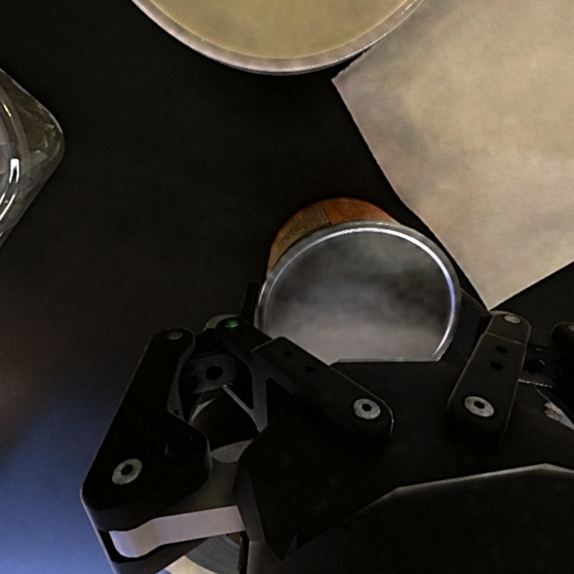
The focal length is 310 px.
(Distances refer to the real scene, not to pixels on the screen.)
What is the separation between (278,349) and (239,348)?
15mm

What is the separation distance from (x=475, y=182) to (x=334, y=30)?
103 mm

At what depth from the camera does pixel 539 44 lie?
0.449 feet

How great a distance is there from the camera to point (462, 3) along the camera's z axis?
13.1 cm

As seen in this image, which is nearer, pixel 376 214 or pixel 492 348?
pixel 492 348

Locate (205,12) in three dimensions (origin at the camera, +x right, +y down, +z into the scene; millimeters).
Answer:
(-29, -97, 110)

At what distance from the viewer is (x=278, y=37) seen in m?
0.115

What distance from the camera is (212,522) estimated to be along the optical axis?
0.067 m

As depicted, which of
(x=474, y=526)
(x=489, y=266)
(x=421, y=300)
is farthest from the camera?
(x=489, y=266)

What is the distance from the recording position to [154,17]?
0.282 ft

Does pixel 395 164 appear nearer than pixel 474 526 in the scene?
No

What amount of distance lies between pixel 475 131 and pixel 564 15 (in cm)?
5.6

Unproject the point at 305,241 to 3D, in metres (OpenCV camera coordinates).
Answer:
(0.007, -0.017, 0.119)

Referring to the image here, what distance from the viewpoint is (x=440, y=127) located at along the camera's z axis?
0.149 metres

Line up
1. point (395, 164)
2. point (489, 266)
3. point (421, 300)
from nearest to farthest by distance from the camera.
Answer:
point (421, 300)
point (395, 164)
point (489, 266)

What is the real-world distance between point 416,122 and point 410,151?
0.013m

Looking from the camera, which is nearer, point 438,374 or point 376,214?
point 438,374

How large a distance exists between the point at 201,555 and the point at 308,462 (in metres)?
0.233

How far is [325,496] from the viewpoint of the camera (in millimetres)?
60

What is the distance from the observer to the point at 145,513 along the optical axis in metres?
0.062

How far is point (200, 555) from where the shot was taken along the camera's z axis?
0.229 m

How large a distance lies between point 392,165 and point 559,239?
0.361 ft

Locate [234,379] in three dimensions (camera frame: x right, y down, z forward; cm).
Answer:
(-1.9, 3.3, 11.5)
